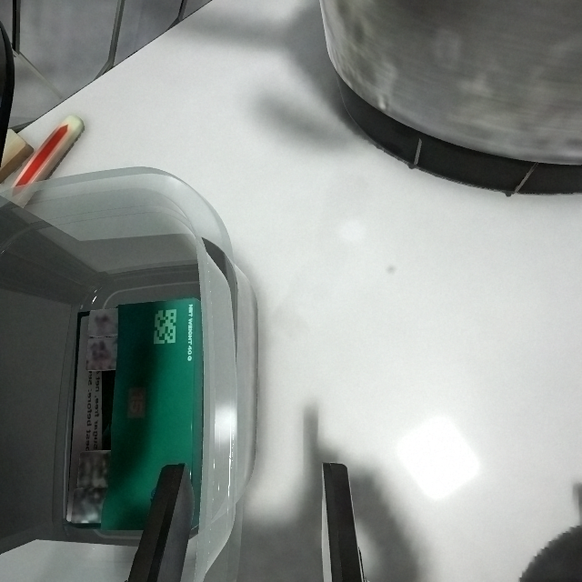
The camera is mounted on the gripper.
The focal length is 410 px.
Operator: Can you see if the point at 148,425 is left of the fingertips? Answer yes or no.
Robot: Yes
Operator: Which one is closer to the fingertips here, the red-striped white utensil at 39,170 or the point at 512,74?
Robot: The point at 512,74
Operator: What is the lateral distance, with direction, from the gripper tips to the point at 501,321?
Robot: 11.8 centimeters right
